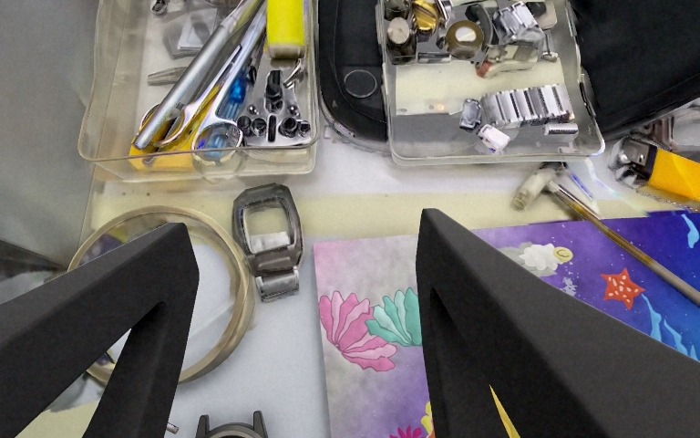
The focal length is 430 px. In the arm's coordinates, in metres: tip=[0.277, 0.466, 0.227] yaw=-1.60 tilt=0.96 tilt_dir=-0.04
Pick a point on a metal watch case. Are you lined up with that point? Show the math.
Metal watch case: at (287, 262)
Where the gripper would land, going straight down: (327, 312)
Offset right in the picture ≈ -0.021 m
Offset up in the picture ≈ 0.024 m
Picture right, in the arm's axes = (cos(yaw), sin(yaw)) = (cos(-1.60), sin(-1.60)) = (-0.029, -1.000)
Picture up, in the arm's axes = (-sin(yaw), cos(yaw)) = (1.000, -0.029)
Move = offset right · picture right + offset up · picture up = -0.021 · (-0.029, -1.000) + 0.024 · (1.000, -0.029) = (0.025, 0.020) m
Goal = tip + move = (0.277, 0.466) + (0.025, 0.020) = (0.302, 0.486) m
Length of the move = √(0.025² + 0.020²) = 0.032 m
Lined up (within 0.02 m)? 0.032 ≥ 0.02, so no
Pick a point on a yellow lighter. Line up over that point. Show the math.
Yellow lighter: at (282, 17)
Where the gripper would land, going straight down: (327, 312)
Offset right in the picture ≈ -0.028 m
Offset up in the picture ≈ 0.160 m
Picture right, in the arm's axes = (cos(yaw), sin(yaw)) = (cos(-1.60), sin(-1.60)) = (-0.029, -1.000)
Picture up, in the arm's axes = (-sin(yaw), cos(yaw)) = (1.000, -0.029)
Move = offset right · picture right + offset up · picture up = -0.028 · (-0.029, -1.000) + 0.160 · (1.000, -0.029) = (0.161, 0.023) m
Goal = tip + move = (0.277, 0.466) + (0.161, 0.023) = (0.438, 0.489) m
Length of the move = √(0.161² + 0.023²) = 0.163 m
Lined up already (within 0.02 m)? 0.163 ≥ 0.02, so no
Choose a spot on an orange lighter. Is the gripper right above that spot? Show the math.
Orange lighter: at (624, 157)
Where the gripper would land, going straight down: (327, 312)
Offset right in the picture ≈ 0.161 m
Offset up in the picture ≈ 0.084 m
Picture right, in the arm's axes = (cos(yaw), sin(yaw)) = (cos(-1.60), sin(-1.60)) = (-0.029, -1.000)
Picture up, in the arm's axes = (-sin(yaw), cos(yaw)) = (1.000, -0.029)
Move = offset right · picture right + offset up · picture up = 0.161 · (-0.029, -1.000) + 0.084 · (1.000, -0.029) = (0.079, -0.163) m
Goal = tip + move = (0.277, 0.466) + (0.079, -0.163) = (0.356, 0.303) m
Length of the move = √(0.079² + (-0.163)²) = 0.181 m
Lined up (within 0.02 m)? 0.181 ≥ 0.02, so no
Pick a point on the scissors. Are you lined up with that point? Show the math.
Scissors: at (243, 52)
Where the gripper would land, going straight down: (327, 312)
Offset right in the picture ≈ -0.051 m
Offset up in the picture ≈ 0.148 m
Picture right, in the arm's axes = (cos(yaw), sin(yaw)) = (cos(-1.60), sin(-1.60)) = (-0.029, -1.000)
Picture up, in the arm's axes = (-sin(yaw), cos(yaw)) = (1.000, -0.029)
Move = offset right · picture right + offset up · picture up = -0.051 · (-0.029, -1.000) + 0.148 · (1.000, -0.029) = (0.149, 0.047) m
Goal = tip + move = (0.277, 0.466) + (0.149, 0.047) = (0.426, 0.513) m
Length of the move = √(0.149² + 0.047²) = 0.156 m
Lined up (within 0.02 m)? 0.156 ≥ 0.02, so no
